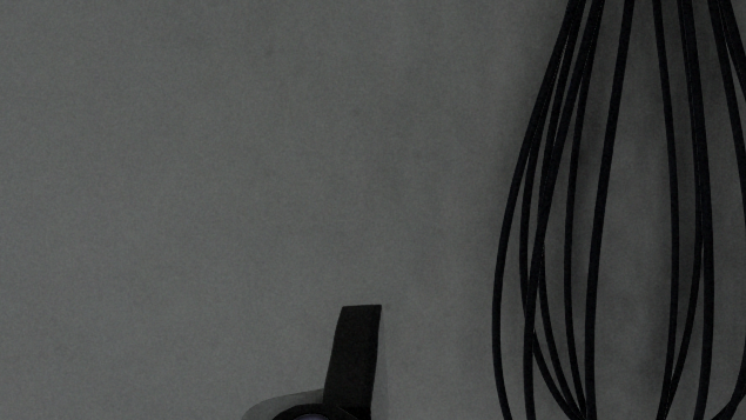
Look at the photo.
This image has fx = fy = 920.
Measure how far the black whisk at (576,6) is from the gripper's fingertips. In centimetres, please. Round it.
Looks like 6 centimetres.
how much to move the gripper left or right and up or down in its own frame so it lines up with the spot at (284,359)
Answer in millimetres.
To line the gripper up with the spot at (284,359) in its own frame, it should move 72 millimetres to the left and 35 millimetres down.
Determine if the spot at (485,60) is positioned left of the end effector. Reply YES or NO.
YES.
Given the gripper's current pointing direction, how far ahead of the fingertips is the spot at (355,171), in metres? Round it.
0.05 metres.
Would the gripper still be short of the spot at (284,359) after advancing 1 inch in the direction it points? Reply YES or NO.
YES.
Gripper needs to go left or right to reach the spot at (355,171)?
From what I can see, left.
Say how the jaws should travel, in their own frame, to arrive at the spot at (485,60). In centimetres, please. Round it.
Shift 2 centimetres to the left, 4 centimetres up and 5 centimetres forward.
